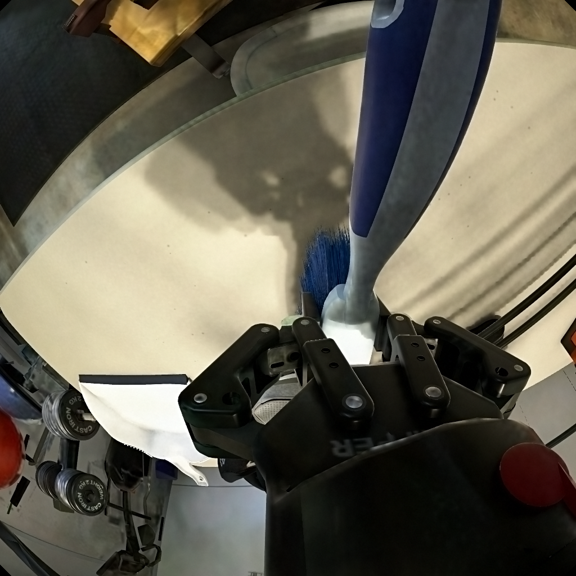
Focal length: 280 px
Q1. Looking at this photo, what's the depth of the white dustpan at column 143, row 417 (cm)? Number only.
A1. 41.8

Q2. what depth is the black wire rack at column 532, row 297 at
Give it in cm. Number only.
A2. 20.2

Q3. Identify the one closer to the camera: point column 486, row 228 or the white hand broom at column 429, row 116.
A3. white hand broom at column 429, row 116

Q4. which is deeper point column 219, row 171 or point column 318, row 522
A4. point column 219, row 171

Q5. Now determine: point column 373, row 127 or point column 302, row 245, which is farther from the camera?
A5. point column 302, row 245

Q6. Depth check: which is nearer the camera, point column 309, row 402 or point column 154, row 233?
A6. point column 309, row 402

